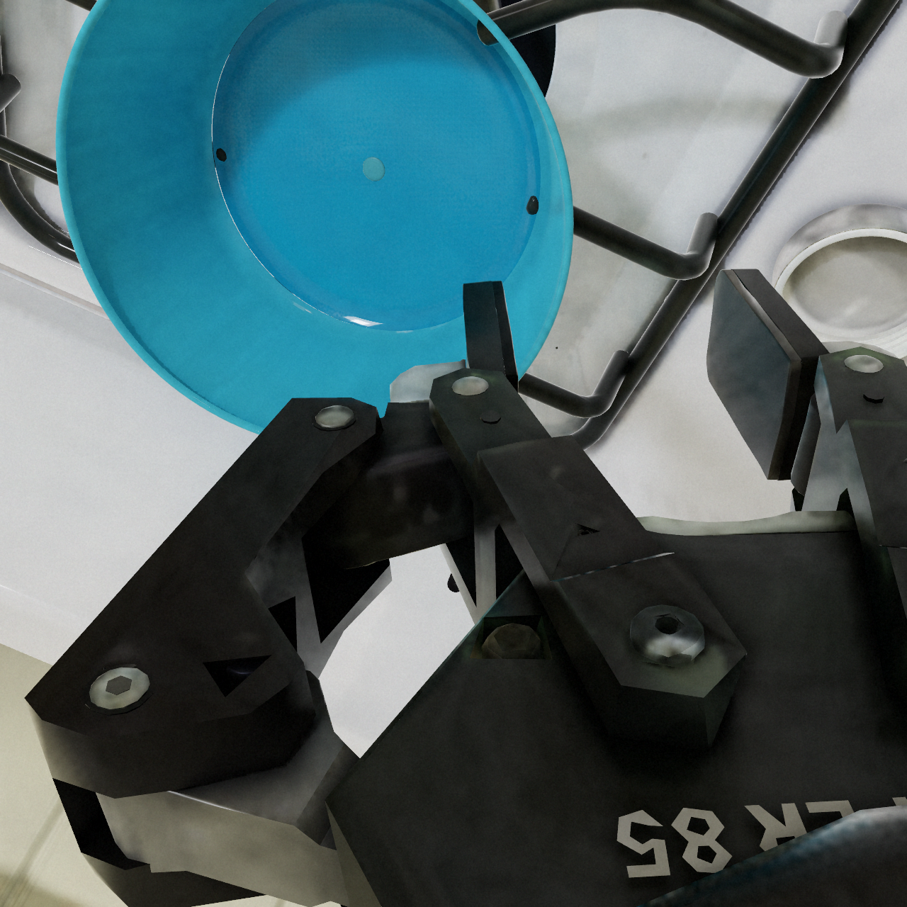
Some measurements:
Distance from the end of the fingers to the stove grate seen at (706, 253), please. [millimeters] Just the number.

87

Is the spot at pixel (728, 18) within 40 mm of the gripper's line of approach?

nope

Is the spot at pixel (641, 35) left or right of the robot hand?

right

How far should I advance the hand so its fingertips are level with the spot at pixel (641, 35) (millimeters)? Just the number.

116

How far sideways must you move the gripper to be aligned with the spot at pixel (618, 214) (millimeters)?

29 to the right

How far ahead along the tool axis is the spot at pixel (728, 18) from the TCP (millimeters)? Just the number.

54

